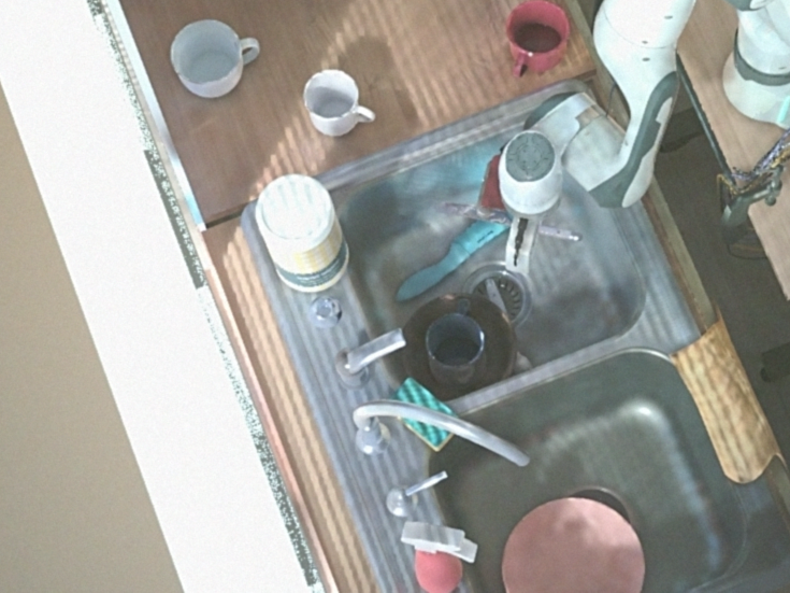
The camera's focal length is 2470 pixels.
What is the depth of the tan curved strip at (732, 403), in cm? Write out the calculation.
Real size ≈ 8.3 cm
Opposite edges: (702, 417), (754, 394)
Size in the image = √((754 − 702)² + (417 − 394)²) = 57 px
Distance = focal length × real size / size in the image = 2470 × 8.3 / 57 = 359.7 cm
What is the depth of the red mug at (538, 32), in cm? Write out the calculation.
Real size ≈ 10.8 cm
Opposite edges: (533, 0), (544, 70)
Size in the image = √((544 − 533)² + (70 − 0)²) = 71 px
Distance = focal length × real size / size in the image = 2470 × 10.8 / 71 = 375.7 cm
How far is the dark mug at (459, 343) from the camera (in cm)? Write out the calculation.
Real size ≈ 8.4 cm
Opposite edges: (428, 350), (483, 339)
Size in the image = √((483 − 428)² + (350 − 339)²) = 56 px
Distance = focal length × real size / size in the image = 2470 × 8.4 / 56 = 370.5 cm
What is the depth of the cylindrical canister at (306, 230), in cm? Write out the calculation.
Real size ≈ 10.6 cm
Opposite edges: (267, 246), (337, 219)
Size in the image = √((337 − 267)² + (246 − 219)²) = 75 px
Distance = focal length × real size / size in the image = 2470 × 10.6 / 75 = 349.1 cm
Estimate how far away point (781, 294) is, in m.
4.531
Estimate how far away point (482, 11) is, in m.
3.756
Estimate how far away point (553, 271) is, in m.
3.801
